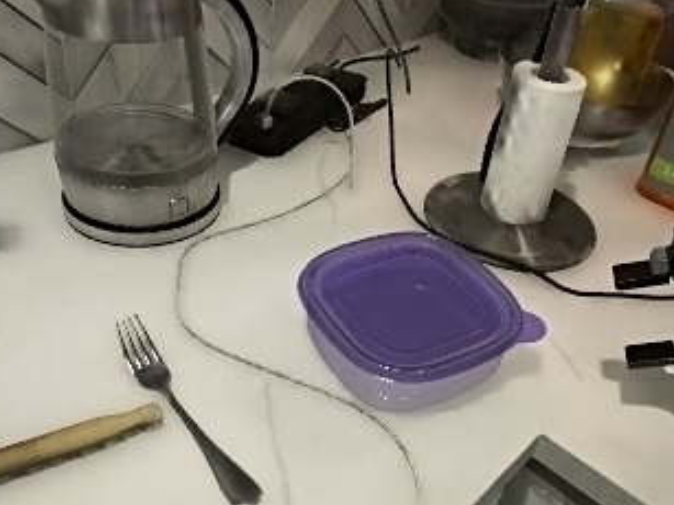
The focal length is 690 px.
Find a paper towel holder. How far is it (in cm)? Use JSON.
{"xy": [519, 187], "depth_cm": 72.9}
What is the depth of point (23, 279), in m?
0.610
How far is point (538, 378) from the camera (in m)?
0.601
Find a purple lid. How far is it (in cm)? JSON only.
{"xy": [378, 319], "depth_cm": 55.6}
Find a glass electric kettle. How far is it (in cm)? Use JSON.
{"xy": [150, 62], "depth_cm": 57.3}
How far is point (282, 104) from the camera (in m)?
0.856
